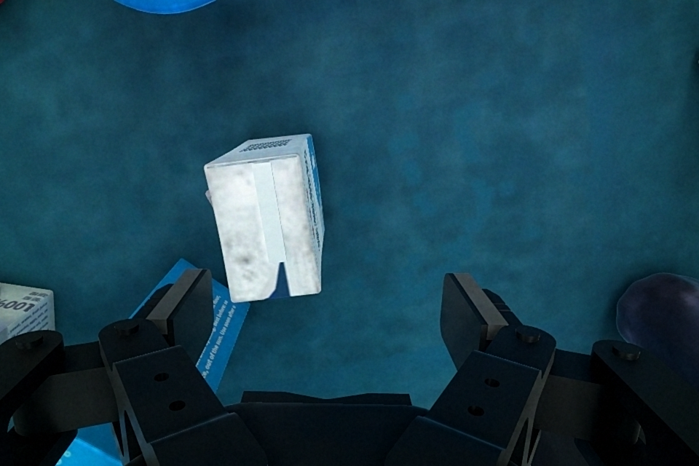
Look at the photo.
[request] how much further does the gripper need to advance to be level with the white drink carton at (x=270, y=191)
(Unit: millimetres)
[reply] 55 millimeters from the fingertips.
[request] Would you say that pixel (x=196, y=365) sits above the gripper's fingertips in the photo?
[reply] No.
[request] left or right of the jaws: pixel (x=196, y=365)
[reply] Left, no doubt.
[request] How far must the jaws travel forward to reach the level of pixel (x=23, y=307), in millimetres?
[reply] Close to 135 millimeters.
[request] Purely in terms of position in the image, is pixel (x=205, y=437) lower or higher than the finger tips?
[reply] Pixel (x=205, y=437) is lower in the image.
